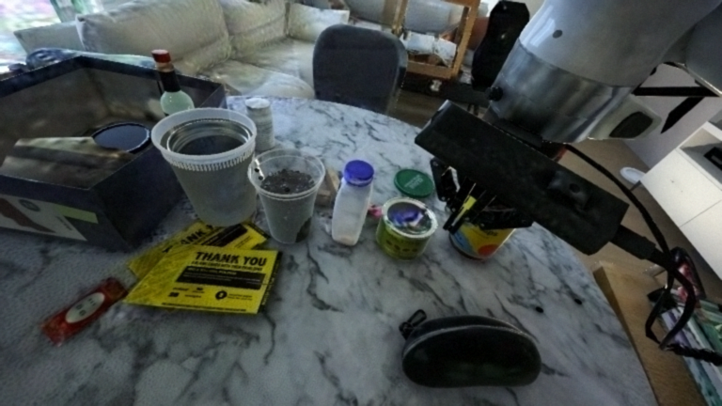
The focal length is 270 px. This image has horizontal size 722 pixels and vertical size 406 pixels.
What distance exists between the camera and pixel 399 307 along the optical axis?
0.371m

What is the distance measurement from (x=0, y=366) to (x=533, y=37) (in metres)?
0.553

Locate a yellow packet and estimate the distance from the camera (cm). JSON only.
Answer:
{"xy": [172, 275], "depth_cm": 33.7}

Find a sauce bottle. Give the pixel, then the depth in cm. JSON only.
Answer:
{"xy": [166, 70], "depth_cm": 42.5}

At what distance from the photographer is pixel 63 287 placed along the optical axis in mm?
323

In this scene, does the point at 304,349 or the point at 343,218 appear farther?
the point at 343,218

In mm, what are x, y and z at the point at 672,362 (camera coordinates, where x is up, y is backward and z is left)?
(-242, -408, -474)

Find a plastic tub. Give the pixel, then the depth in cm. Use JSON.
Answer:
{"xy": [224, 172], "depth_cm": 32.8}

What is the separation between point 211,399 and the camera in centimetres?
27.1

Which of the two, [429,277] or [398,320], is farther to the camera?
[429,277]

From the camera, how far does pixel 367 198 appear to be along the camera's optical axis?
366 millimetres

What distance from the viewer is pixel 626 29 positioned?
5.95 inches

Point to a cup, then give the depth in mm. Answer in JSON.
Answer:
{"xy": [302, 187], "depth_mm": 333}

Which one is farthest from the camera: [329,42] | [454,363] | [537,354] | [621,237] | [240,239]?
[329,42]

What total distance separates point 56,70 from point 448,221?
698 mm

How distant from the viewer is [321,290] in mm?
371

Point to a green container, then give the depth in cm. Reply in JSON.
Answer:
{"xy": [419, 220], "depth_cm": 42.7}

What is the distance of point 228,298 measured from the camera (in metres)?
0.323

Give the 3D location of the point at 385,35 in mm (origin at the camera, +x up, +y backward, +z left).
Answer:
(798, -1275, -118)

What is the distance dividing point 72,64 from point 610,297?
106.4cm

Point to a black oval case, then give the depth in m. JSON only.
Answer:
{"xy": [464, 342], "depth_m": 0.279}

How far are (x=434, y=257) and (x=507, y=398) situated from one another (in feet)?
0.637

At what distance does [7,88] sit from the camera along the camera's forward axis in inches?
16.00
